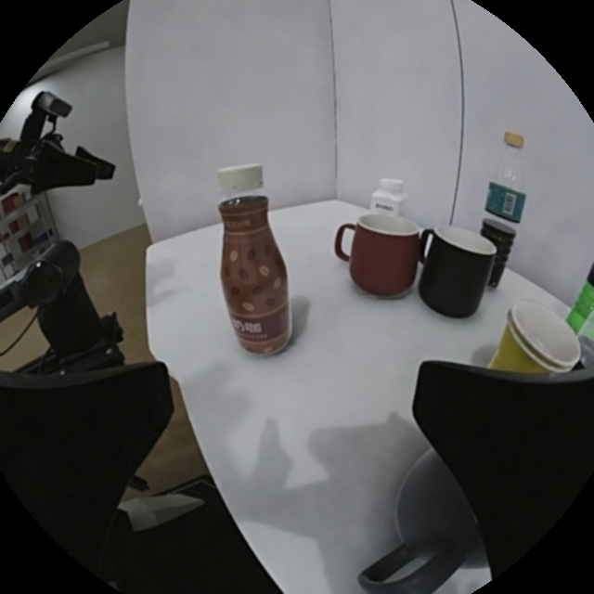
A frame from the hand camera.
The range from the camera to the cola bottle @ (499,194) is 8 in.
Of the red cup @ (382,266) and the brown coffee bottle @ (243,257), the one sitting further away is the red cup.
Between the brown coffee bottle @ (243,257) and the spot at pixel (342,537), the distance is 8 in.
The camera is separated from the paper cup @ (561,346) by 4 in.
